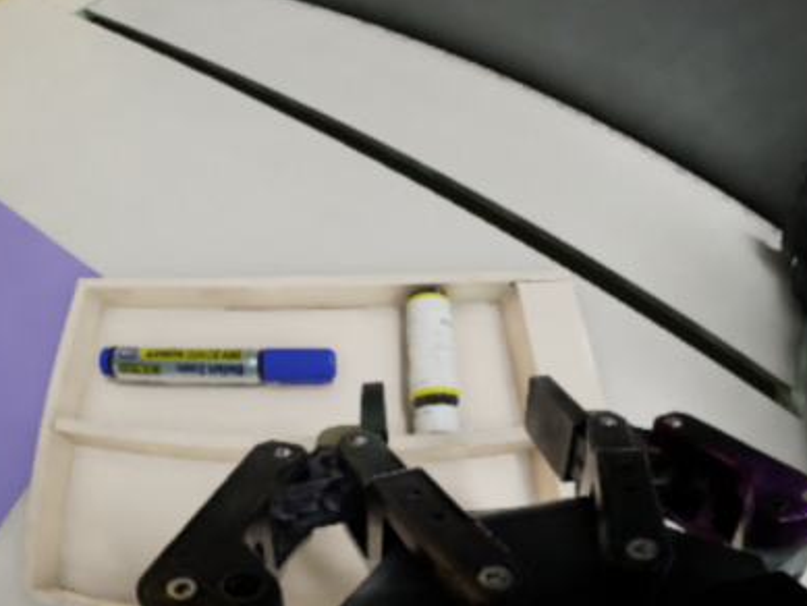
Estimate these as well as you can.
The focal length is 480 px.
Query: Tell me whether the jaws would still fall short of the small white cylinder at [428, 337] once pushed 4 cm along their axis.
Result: yes
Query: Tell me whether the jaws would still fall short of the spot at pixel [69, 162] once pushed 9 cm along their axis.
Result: yes
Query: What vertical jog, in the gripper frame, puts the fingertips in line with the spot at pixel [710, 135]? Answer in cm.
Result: The gripper should go 12.6 cm up.
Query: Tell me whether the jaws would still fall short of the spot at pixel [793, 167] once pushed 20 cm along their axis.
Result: no
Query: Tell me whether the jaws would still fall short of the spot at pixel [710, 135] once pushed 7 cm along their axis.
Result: yes
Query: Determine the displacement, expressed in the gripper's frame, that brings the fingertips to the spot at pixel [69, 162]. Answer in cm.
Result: The gripper should go 28.4 cm to the left, 10.2 cm up and 21.2 cm forward.
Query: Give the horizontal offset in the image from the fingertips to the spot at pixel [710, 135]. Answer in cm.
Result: It's 26.0 cm to the right.
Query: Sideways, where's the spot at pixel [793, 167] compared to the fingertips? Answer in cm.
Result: 32.1 cm to the right, roughly.
